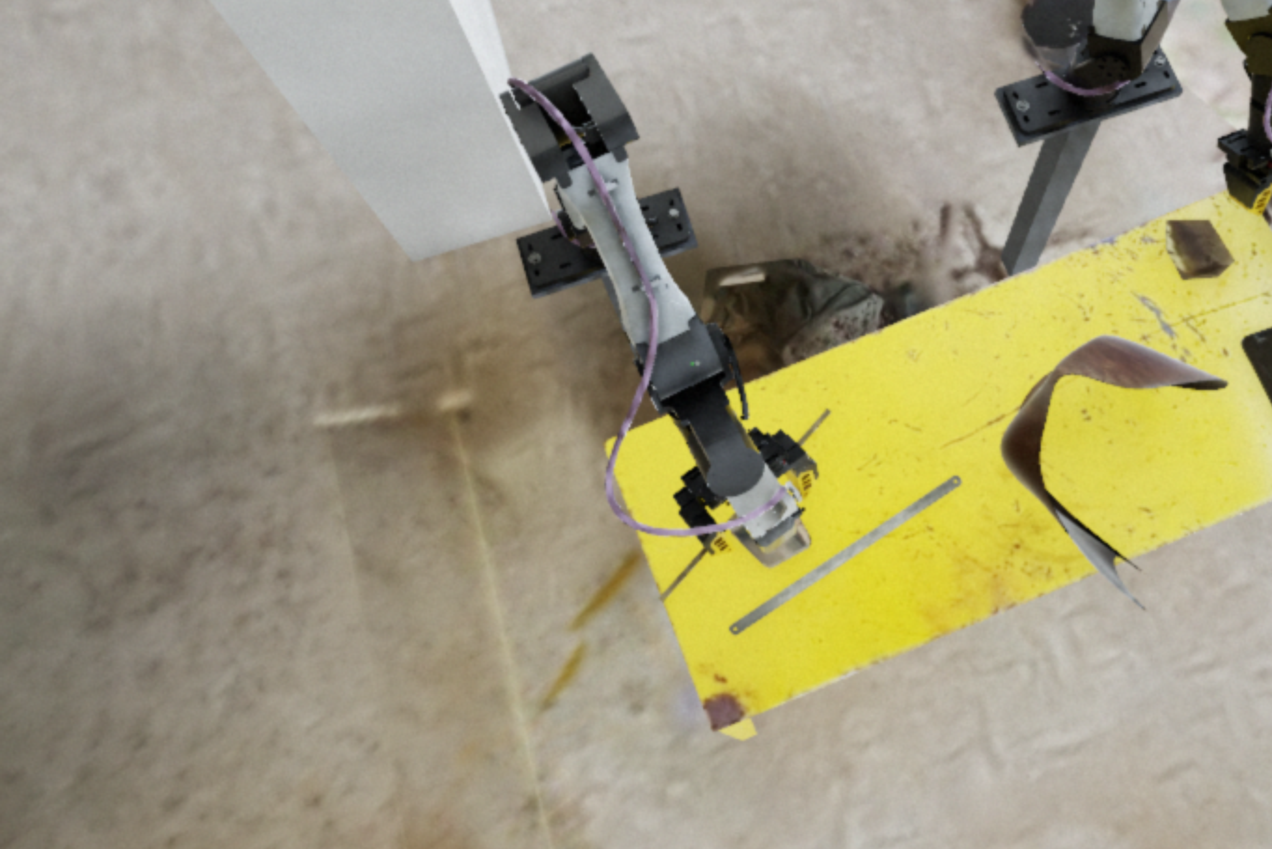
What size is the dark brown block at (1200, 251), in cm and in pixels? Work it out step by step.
Actual size ~ 7.0 cm
Endpoints: (1200, 220), (1200, 278)
Size in pixels = 278 - 220 = 58 px
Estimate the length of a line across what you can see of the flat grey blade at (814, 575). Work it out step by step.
Actual size ~ 30.4 cm
Endpoints: (731, 631), (960, 478)
Size in pixels = sqrt((960 - 731)**2 + (631 - 478)**2) = 275 px
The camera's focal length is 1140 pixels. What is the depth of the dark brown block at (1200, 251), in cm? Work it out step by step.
Distance = focal length * actual size / size in pixels = 1140 * 7.0 / 58 = 137.6 cm
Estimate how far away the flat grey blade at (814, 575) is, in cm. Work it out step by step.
Distance = focal length * actual size / size in pixels = 1140 * 30.4 / 275 = 126.0 cm
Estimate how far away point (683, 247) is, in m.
1.374
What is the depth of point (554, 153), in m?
0.938
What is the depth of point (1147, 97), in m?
1.387
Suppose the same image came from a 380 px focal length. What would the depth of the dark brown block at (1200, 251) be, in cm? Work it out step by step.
Distance = focal length * actual size / size in pixels = 380 * 7.0 / 58 = 45.9 cm
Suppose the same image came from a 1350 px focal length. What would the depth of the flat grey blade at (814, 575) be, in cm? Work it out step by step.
Distance = focal length * actual size / size in pixels = 1350 * 30.4 / 275 = 149.2 cm
